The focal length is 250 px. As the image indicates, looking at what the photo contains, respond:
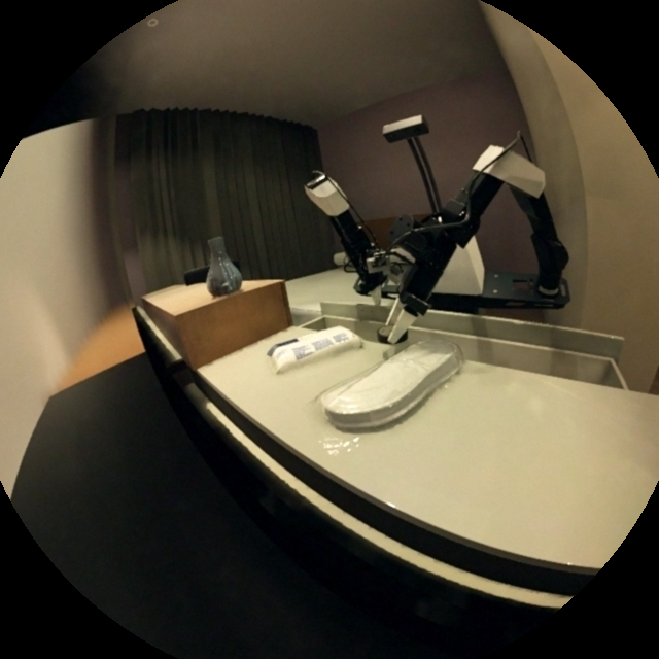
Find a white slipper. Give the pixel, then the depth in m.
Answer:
(419, 374), 0.340 m

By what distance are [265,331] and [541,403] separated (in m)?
0.662

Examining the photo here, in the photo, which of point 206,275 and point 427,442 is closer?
point 427,442

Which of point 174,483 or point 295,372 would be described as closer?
point 295,372

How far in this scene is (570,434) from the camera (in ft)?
0.631

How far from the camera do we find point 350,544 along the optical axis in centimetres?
22.6

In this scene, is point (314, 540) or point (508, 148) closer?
point (314, 540)

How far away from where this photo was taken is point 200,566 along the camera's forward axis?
0.485 m

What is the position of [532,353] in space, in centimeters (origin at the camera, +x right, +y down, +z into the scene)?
(54.4, 6.5, 51.1)

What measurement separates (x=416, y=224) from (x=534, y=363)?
0.519m

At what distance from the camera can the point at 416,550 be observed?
0.655 ft

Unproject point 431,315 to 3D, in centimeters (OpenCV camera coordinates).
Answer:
(31.1, -4.2, 71.5)

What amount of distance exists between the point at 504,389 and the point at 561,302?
0.503m

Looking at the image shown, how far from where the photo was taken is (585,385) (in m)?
0.252

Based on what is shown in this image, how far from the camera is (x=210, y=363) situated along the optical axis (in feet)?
1.898

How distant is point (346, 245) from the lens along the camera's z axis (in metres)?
0.819

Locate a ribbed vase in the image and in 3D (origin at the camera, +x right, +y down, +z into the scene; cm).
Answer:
(228, 281), at (-26.3, -12.4, 60.3)

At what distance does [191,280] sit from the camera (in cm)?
134.4

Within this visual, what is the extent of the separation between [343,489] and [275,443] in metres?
0.132
